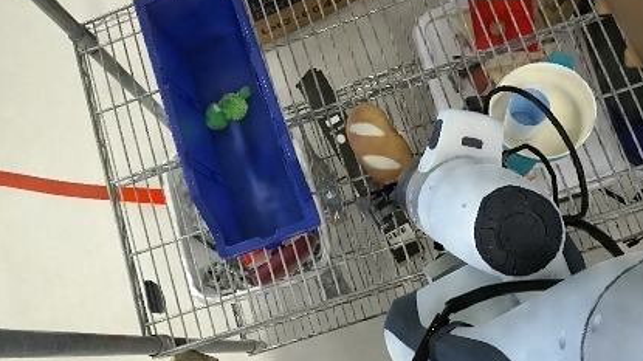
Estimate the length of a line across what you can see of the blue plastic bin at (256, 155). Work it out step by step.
Real size ≈ 13.7 cm
Opposite edges: (172, 131), (275, 95)
Size in pixels = √((275 − 172)² + (131 − 95)²) = 109 px
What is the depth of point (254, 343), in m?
1.470
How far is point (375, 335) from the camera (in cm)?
155.3
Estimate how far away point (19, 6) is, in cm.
192.9
